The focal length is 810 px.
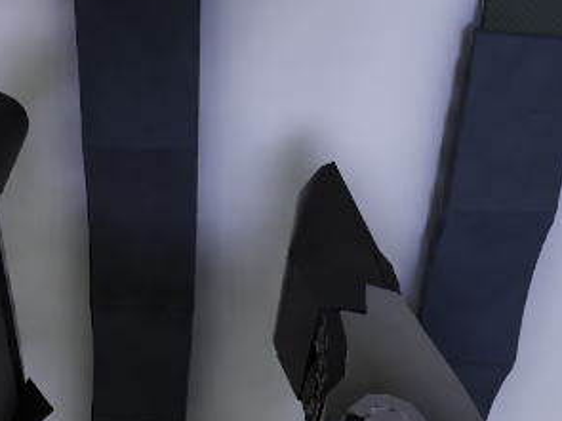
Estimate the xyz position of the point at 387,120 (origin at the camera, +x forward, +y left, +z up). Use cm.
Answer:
(15.9, -2.0, 1.7)

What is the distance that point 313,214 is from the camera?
12.1 cm

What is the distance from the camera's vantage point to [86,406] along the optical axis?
18.4 centimetres

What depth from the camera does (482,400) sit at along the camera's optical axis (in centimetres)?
18.6

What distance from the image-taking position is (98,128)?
0.14 meters

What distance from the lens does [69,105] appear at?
149mm

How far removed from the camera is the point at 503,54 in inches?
5.75

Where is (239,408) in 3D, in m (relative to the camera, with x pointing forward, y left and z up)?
(0.189, 0.010, -0.046)

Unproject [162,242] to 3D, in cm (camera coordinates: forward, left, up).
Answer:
(15.7, 2.3, -0.6)

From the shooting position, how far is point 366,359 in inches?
4.06

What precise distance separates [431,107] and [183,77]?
0.05 metres

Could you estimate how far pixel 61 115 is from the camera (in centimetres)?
15.0

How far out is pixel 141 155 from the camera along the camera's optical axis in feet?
0.48
